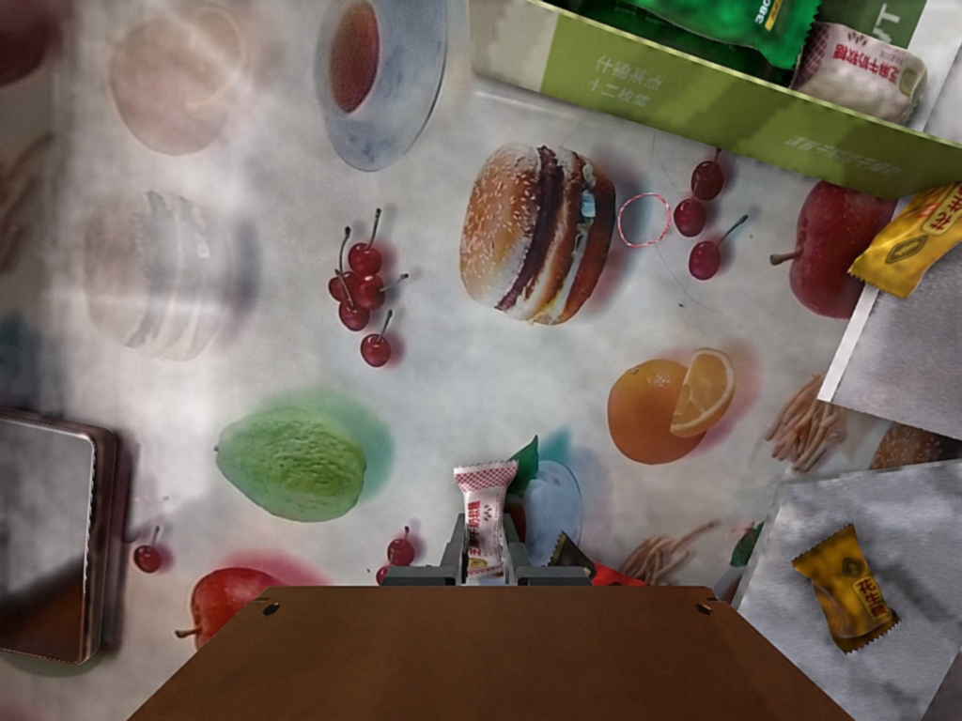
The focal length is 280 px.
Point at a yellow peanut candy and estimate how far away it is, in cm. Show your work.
Pixel: (842, 557)
Edge pixels: (820, 605), (873, 576)
Size in pixels = √((873 - 820)² + (605 - 576)²) = 60 px
Actual size ≈ 3.8 cm
Distance from the camera = focal length · actual size / size in pixels = 280 · 3.8 / 60 = 17.7 cm
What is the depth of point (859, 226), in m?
0.162
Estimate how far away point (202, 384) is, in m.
0.172
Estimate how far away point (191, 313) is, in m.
0.167
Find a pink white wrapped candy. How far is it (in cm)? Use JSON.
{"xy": [480, 495], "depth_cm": 16.3}
